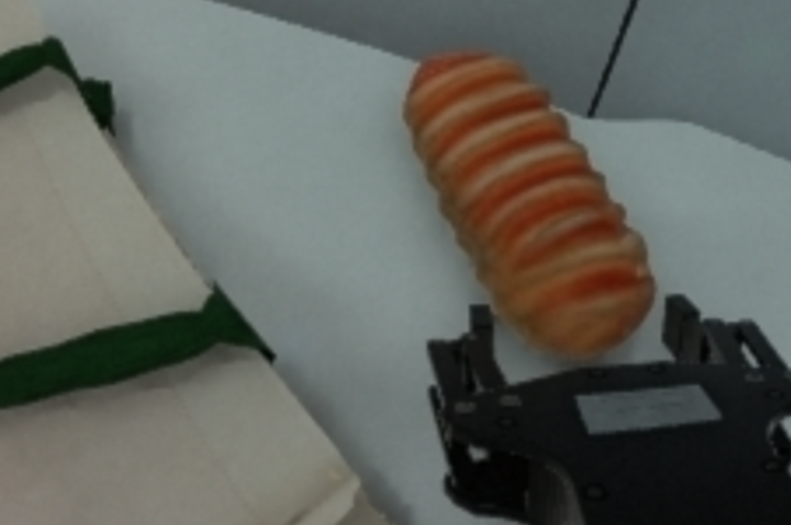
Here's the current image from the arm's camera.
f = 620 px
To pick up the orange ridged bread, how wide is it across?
roughly 63 mm
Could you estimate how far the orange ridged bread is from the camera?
Its depth is about 231 mm.
